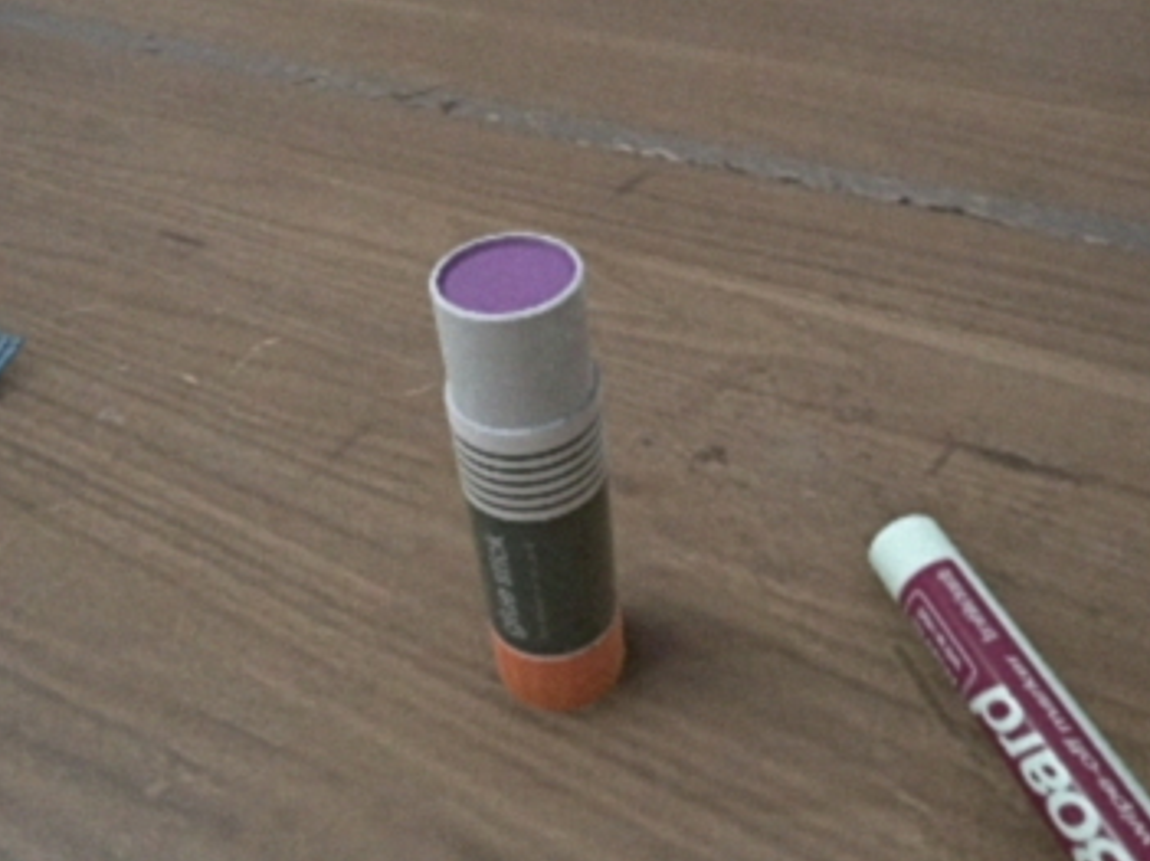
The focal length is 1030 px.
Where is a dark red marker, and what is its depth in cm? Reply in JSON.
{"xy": [1141, 859], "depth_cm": 16.0}
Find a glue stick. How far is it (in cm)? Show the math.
Location: (496, 289)
Endpoints: (462, 483), (605, 461)
Size in pixels = √((605 − 462)² + (483 − 461)²) = 145 px
Physical size ≈ 2.5 cm
Distance = focal length × physical size / size in pixels = 1030 × 2.5 / 145 = 17.8 cm
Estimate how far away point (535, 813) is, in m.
0.191
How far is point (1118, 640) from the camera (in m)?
0.212
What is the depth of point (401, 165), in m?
0.415
